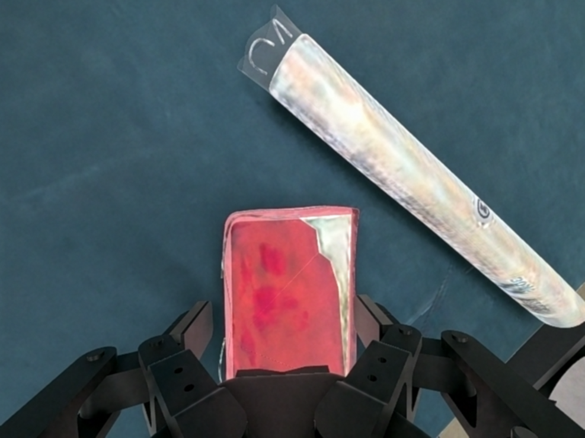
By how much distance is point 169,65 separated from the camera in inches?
5.24

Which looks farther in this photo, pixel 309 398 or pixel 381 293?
pixel 381 293

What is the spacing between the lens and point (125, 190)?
0.13m

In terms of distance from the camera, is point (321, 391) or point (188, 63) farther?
point (188, 63)

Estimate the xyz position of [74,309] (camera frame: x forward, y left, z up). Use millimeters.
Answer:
(131, 126, -52)

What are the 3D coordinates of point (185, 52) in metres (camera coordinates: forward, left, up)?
(0.134, 0.063, 0.098)

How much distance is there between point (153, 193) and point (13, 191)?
0.07 metres

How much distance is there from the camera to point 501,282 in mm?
178

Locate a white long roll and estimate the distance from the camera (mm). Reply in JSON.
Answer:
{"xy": [439, 197], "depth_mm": 143}

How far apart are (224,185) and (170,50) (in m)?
0.08

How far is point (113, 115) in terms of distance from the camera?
12.9cm

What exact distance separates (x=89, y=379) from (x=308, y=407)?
70mm

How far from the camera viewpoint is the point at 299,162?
0.16 meters

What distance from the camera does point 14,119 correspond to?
0.12 meters

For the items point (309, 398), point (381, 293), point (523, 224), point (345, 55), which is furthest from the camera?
point (523, 224)

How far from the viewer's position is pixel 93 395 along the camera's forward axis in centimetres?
7.9

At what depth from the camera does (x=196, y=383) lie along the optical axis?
63 millimetres

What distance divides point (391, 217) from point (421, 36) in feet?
0.45
